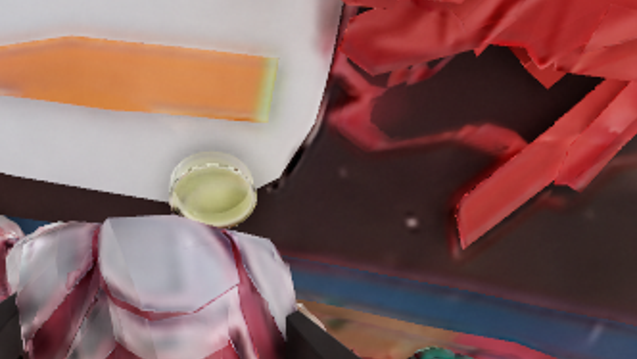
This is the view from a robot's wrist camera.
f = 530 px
- Work out how far the small yellow cap at (198,191) is from the camera's viewpoint. (Unit: centimetres) A rough figure will do. Format: JSON
- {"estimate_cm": 21}
- For this image, determine the depth of point (542,16). (Unit: centimetres) A rough figure will do. Format: JSON
- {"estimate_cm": 16}
- How far away from the viewer does point (540,102) sit? (Unit: centimetres) A rough figure will do. Format: JSON
- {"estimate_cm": 23}
- So how far away from us is point (317,214) in this picture? (Unit: centimetres) A rough figure will do. Format: JSON
- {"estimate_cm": 23}
